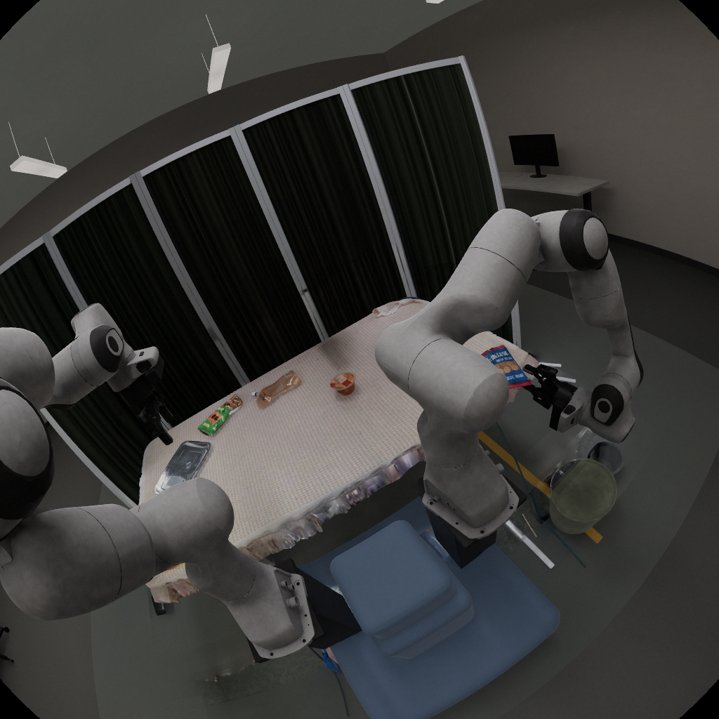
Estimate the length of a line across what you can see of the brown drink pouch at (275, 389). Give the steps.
Physical span ≈ 18.5 cm
Edges: (256, 402), (297, 375)
Span in pixels = √((297 - 256)² + (402 - 375)²) = 49 px
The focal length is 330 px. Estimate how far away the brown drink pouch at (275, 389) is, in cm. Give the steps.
Depth = focal length · physical span / span in pixels = 330 · 18.5 / 49 = 124.6 cm
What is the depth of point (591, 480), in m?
1.02
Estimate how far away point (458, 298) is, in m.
0.46
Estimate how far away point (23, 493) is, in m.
0.12
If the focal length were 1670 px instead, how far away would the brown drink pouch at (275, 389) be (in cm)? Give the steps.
Depth = focal length · physical span / span in pixels = 1670 · 18.5 / 49 = 630.5 cm
